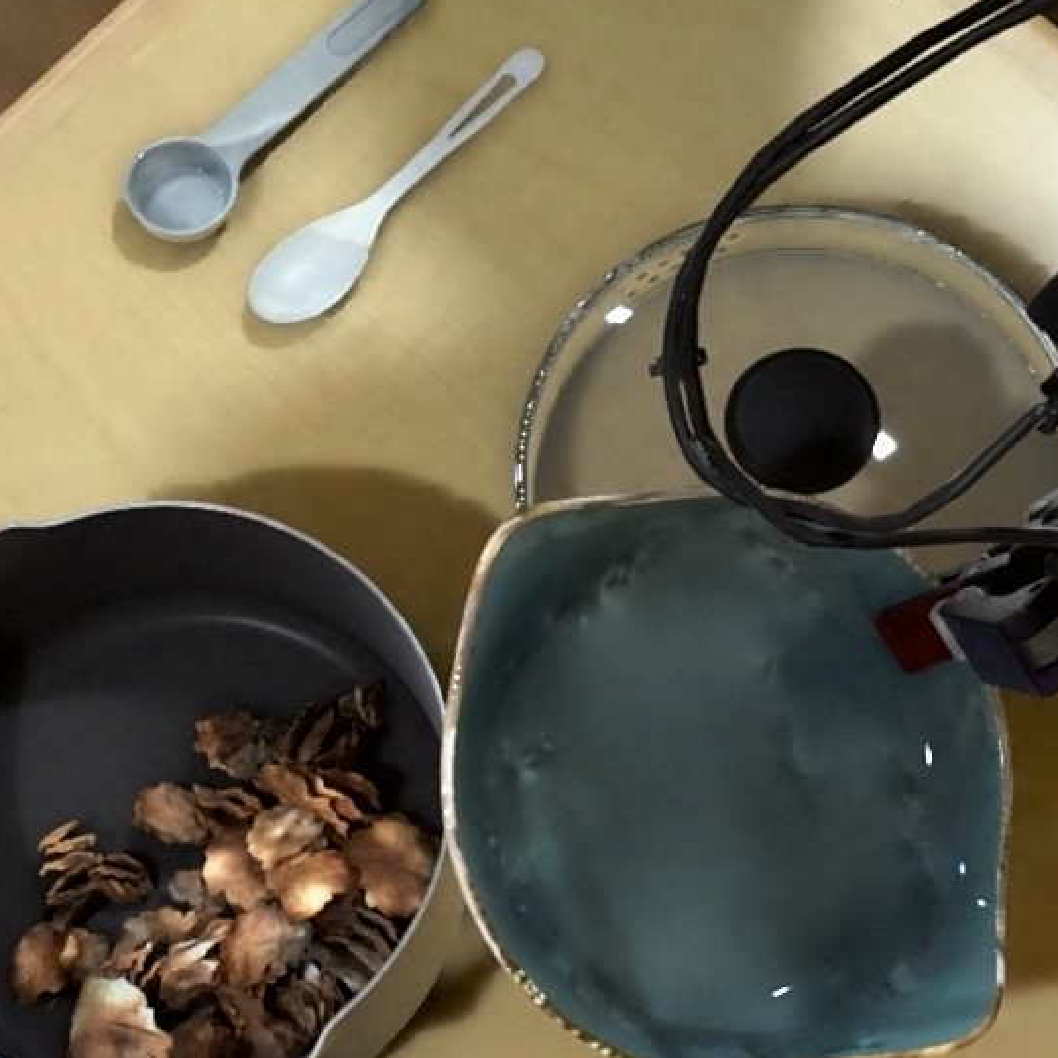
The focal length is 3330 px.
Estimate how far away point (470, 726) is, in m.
1.01
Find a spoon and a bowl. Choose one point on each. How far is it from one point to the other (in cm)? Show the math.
Spoon: at (276, 284), depth ≈ 124.9 cm
Bowl: at (822, 905), depth ≈ 105.1 cm
Difference in the image plane ≈ 29.4 cm
Depth difference = 124.9 - 105.1 = 19.8 cm
Distance = √(difference in the image plane² + depth difference²) = √(29.4² + 19.8²) = 35.4 cm
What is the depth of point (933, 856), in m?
1.05
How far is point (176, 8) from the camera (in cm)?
129.1
